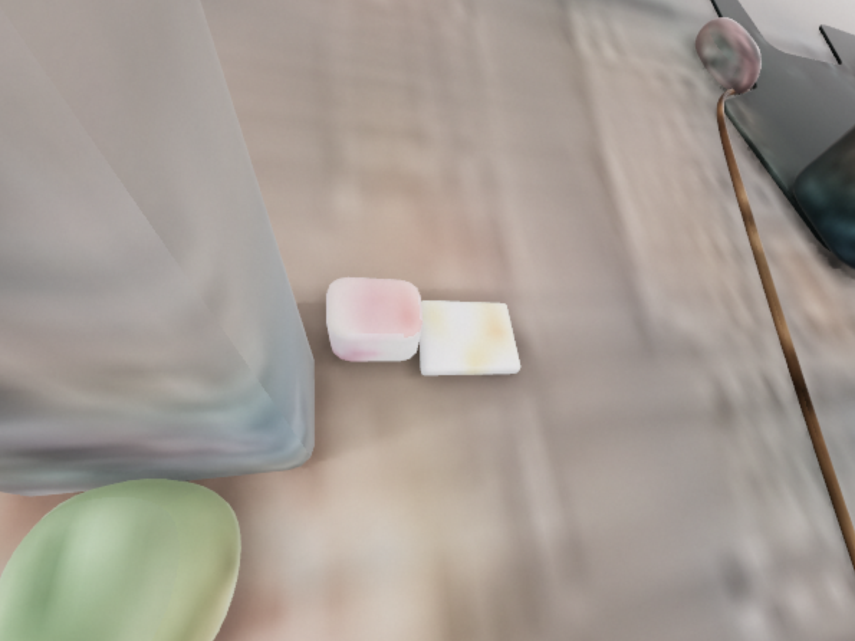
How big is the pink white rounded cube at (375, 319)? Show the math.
Actual size ≈ 3.6 cm
Edges: (326, 319), (422, 319)
Size in the image = 422 − 326 = 96 px
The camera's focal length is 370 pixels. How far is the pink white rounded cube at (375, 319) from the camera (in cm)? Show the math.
Distance = focal length × actual size ÷ size in the image = 370 × 3.6 ÷ 96 = 13.9 cm
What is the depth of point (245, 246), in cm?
6.5
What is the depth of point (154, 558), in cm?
8.7
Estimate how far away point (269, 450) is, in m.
0.104
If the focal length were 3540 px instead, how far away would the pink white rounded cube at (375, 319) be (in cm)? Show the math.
Distance = focal length × actual size ÷ size in the image = 3540 × 3.6 ÷ 96 = 132.8 cm
